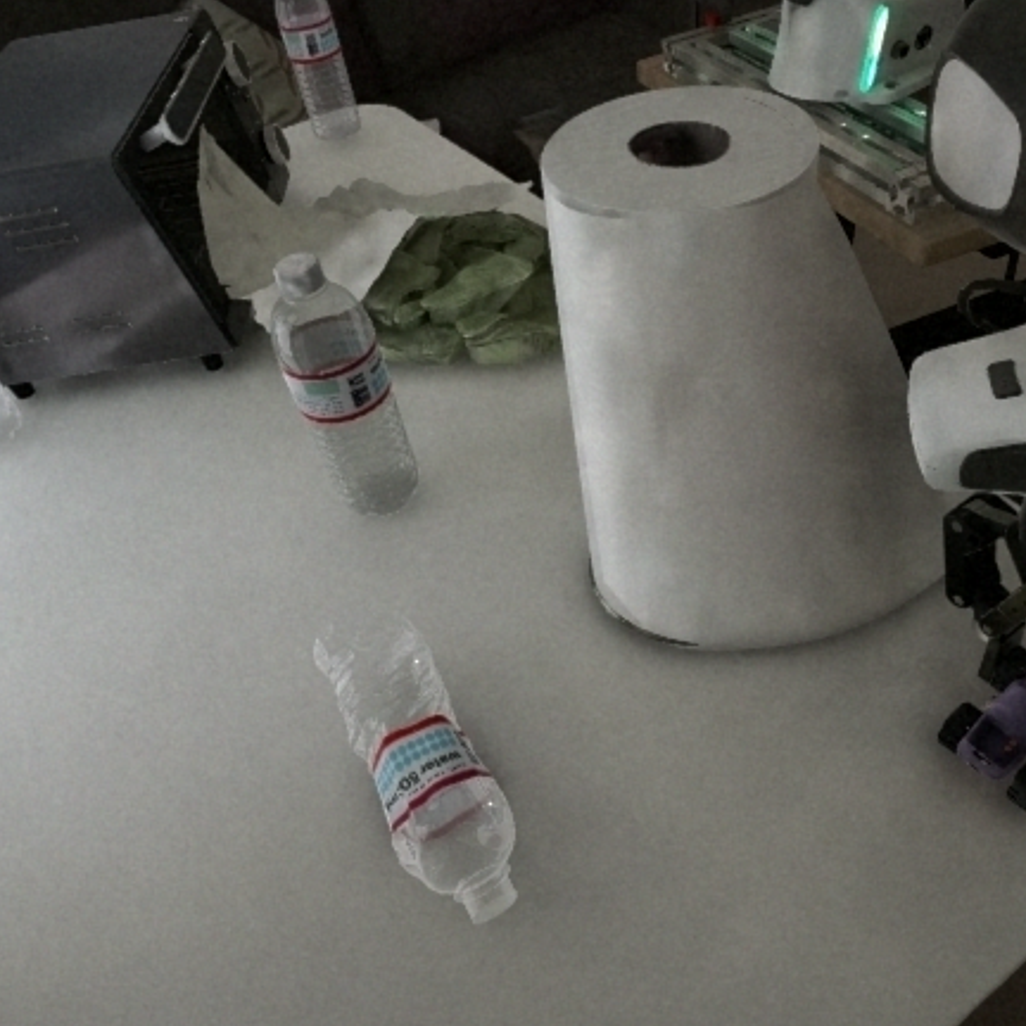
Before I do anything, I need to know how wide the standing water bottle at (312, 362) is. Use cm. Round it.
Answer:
6
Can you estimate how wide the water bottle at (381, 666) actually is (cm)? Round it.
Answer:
5
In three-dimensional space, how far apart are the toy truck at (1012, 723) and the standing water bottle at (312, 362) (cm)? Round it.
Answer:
43
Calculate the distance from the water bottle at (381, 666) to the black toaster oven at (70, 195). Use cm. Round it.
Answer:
45
